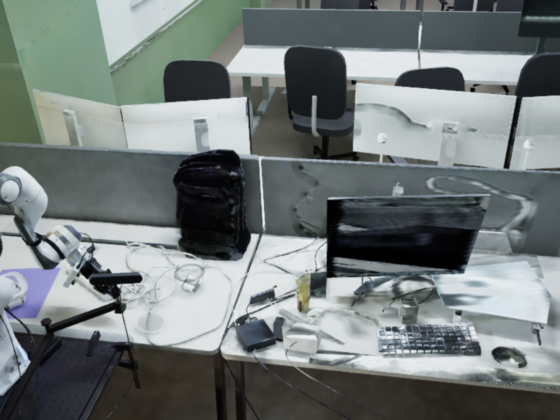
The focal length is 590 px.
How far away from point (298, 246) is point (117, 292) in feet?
3.152

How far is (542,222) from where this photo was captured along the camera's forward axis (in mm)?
2512

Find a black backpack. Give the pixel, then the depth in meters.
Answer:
[207, 207], 2.584 meters

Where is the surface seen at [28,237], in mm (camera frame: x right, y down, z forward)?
(-876, 95, 2036)

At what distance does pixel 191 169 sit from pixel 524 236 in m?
1.478

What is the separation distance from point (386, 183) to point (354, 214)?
41.6cm

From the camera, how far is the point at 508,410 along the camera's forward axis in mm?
2766

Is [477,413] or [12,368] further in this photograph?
[477,413]

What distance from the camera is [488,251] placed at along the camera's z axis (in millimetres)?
2625

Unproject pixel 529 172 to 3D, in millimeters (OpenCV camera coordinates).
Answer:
(1021, -154, 2402)

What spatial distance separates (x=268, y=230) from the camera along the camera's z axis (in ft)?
9.118

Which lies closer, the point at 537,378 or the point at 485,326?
the point at 537,378

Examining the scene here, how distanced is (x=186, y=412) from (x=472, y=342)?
4.663 ft

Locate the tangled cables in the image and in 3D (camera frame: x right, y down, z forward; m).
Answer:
(165,252), at (-0.522, 0.194, 2.662)

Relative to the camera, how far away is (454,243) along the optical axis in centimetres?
224.2

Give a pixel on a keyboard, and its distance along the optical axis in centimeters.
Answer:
(430, 340), 214.2 centimeters

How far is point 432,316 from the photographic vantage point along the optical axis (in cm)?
227.9

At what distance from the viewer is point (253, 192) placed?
8.803 feet

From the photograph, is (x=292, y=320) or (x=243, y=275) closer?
(x=292, y=320)

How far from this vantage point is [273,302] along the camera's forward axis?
2.373m
